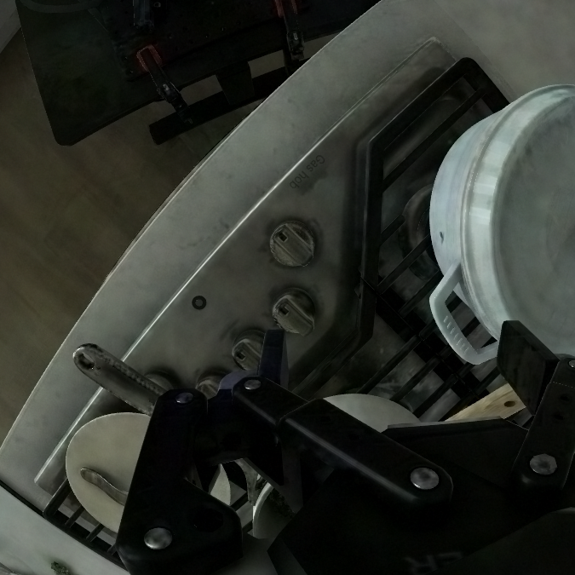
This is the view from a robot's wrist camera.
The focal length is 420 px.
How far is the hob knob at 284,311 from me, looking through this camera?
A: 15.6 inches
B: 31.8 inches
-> A
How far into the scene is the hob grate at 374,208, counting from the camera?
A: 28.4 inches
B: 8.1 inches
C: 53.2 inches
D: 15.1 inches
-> D
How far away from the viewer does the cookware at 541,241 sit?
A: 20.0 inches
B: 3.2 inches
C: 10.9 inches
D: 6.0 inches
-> C
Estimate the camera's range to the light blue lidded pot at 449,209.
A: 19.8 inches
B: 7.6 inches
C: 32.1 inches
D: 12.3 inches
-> D
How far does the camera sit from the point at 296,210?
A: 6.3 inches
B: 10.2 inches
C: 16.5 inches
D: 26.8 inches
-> C
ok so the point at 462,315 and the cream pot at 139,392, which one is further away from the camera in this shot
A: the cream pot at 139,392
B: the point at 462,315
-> B
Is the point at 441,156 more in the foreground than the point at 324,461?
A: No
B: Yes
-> A
